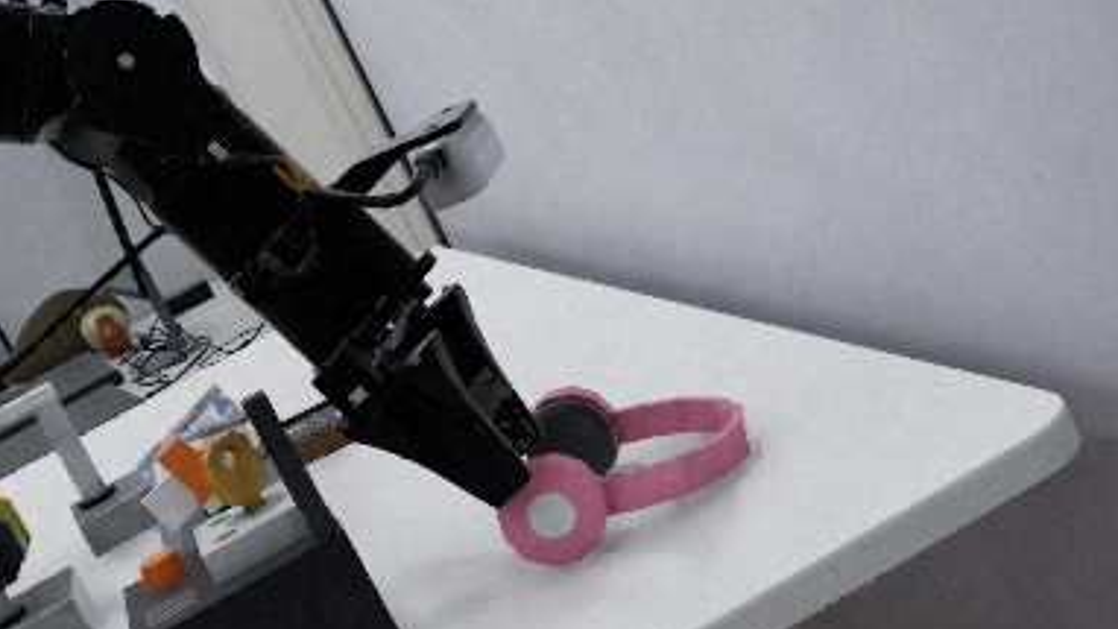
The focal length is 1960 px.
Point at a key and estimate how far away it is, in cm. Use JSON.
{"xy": [229, 484], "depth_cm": 85.4}
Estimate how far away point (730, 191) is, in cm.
110.7
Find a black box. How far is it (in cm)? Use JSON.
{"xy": [288, 598], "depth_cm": 81.6}
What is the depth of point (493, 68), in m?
1.50
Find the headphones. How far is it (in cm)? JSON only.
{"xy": [554, 507], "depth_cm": 81.3}
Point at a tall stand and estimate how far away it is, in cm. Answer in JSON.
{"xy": [115, 528], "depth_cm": 128.2}
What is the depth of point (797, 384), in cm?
90.5
